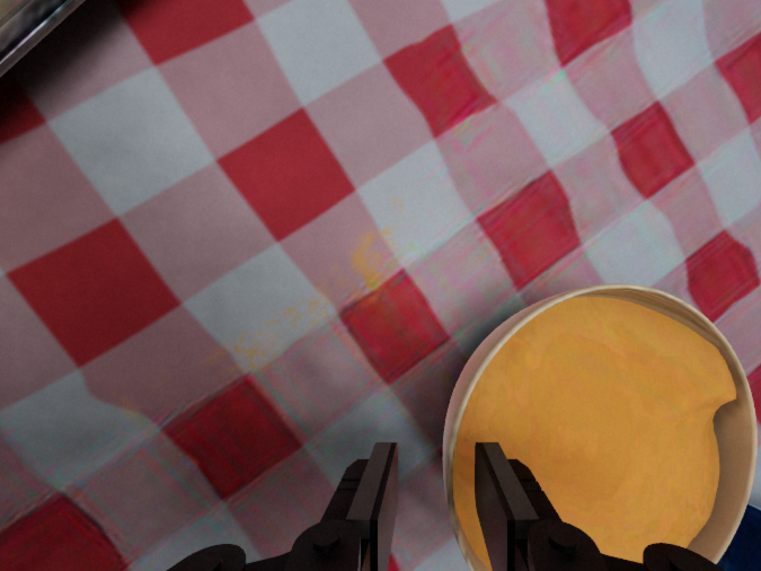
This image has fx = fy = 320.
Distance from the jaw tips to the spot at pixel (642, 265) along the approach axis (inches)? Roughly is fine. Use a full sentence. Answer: The approach-axis offset between the TCP and the spot at pixel (642, 265) is 3 inches.
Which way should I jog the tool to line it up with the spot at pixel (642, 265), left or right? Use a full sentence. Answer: The side of the gripper that the spot at pixel (642, 265) is on is the right.
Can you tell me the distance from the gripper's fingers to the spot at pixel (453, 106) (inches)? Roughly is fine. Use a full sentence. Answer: The spot at pixel (453, 106) lies roughly 6 inches from the fingertips.
